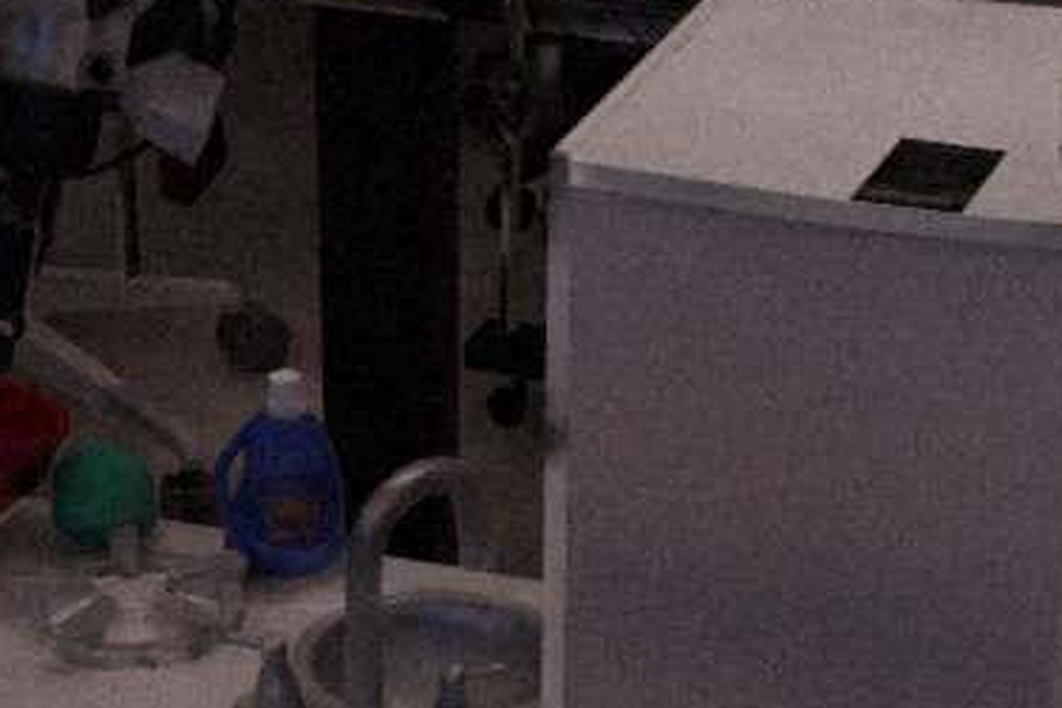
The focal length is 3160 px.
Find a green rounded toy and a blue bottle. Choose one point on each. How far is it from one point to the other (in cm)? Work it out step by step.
Green rounded toy: at (128, 491), depth ≈ 189.5 cm
Blue bottle: at (290, 485), depth ≈ 184.6 cm
Difference in the image plane ≈ 9.7 cm
Depth difference = 189.5 − 184.6 = 4.9 cm
Straight-line distance = √(difference in the image plane² + depth difference²) = √(9.7² + 4.9²) = 10.9 cm
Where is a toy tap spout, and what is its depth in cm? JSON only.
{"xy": [361, 627], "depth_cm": 164.5}
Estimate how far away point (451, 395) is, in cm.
212.9
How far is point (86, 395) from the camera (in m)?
2.936
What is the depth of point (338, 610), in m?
1.844
